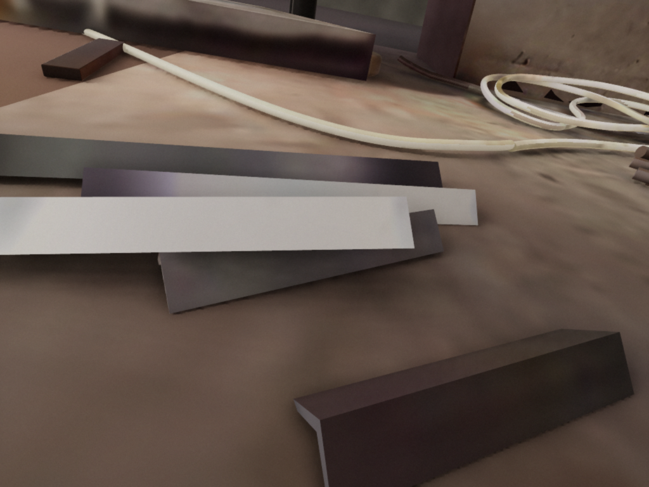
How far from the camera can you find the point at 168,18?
1.558ft

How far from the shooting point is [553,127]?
0.475 metres

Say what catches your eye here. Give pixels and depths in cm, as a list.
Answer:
- dark offcut [84,64]: 33.3 cm
- bright offcut [329,216]: 14.1 cm
- dark cable [417,68]: 66.6 cm

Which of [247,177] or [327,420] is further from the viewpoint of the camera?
[247,177]

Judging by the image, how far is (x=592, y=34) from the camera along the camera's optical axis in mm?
614

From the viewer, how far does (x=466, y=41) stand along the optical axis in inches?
24.29

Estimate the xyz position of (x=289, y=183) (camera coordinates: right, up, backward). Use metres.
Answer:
(-0.019, 0.032, -0.195)

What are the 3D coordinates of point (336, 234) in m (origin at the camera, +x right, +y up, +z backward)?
(0.004, 0.003, -0.138)

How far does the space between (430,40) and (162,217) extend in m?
0.882

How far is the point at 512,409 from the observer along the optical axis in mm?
112

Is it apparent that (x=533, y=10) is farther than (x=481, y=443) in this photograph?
Yes

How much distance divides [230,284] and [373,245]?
0.057m

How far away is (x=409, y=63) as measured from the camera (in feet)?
2.205

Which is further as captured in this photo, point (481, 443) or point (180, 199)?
point (180, 199)

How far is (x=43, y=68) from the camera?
1.033 feet

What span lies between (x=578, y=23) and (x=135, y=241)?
2.541 feet

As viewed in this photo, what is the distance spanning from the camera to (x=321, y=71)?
51.8 centimetres

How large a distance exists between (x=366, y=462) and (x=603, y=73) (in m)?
0.819
